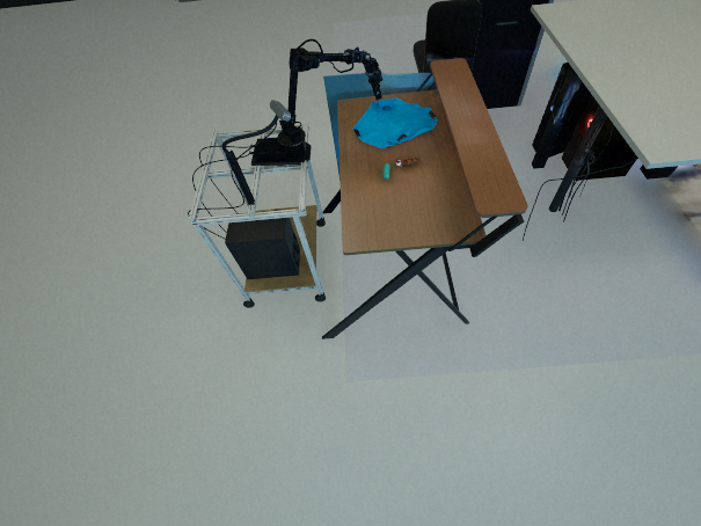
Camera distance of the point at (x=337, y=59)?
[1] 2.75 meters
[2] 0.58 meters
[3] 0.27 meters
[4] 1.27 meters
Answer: 4
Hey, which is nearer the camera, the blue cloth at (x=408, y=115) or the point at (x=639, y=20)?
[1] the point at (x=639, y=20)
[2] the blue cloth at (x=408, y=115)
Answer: 2
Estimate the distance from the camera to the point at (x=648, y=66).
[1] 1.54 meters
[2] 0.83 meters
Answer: 1
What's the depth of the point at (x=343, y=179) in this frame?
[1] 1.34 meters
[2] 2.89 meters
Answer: 1
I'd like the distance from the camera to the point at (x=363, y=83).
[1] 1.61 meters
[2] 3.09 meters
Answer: 1
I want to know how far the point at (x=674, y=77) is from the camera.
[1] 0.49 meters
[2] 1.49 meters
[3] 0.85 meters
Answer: 2
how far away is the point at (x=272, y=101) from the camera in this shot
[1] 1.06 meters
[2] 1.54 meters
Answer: 1
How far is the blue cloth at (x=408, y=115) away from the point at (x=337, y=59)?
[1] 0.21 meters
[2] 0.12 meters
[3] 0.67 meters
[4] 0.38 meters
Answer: 4
